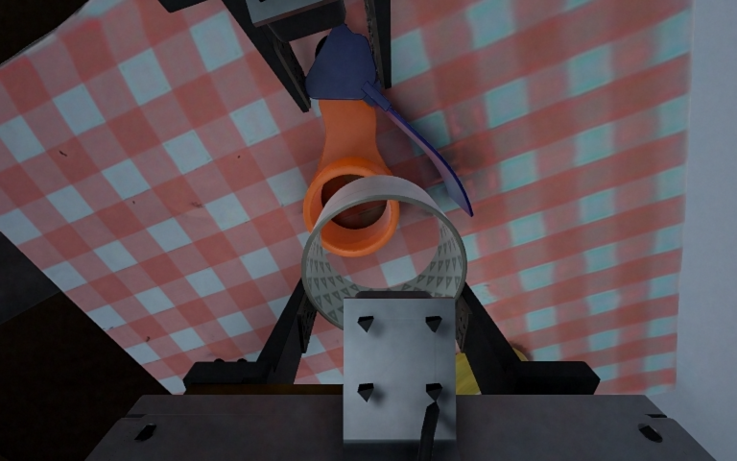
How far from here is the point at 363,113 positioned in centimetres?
21.6

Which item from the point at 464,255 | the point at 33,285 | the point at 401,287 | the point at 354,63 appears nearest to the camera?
the point at 464,255

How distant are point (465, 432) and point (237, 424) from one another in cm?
5.9

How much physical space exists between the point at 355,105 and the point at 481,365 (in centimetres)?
19.4

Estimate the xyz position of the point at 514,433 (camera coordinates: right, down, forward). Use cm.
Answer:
(3.7, 5.1, 6.8)

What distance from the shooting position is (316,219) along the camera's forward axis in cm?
21.6

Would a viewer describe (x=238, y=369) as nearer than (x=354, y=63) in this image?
Yes

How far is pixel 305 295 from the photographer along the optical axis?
0.450ft

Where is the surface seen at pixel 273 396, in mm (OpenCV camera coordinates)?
(-27, 48, 77)

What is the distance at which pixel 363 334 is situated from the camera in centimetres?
6.5

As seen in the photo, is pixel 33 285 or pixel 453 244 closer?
pixel 453 244

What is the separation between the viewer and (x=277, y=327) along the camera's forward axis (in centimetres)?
11.5

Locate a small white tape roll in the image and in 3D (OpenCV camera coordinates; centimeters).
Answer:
(314, 278), at (-2.9, 2.6, 14.5)

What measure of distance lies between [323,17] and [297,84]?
0.076 m

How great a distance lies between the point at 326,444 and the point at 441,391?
0.102ft

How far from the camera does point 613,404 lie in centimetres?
7.5

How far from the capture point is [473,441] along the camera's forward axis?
0.219ft

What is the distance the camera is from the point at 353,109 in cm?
21.4
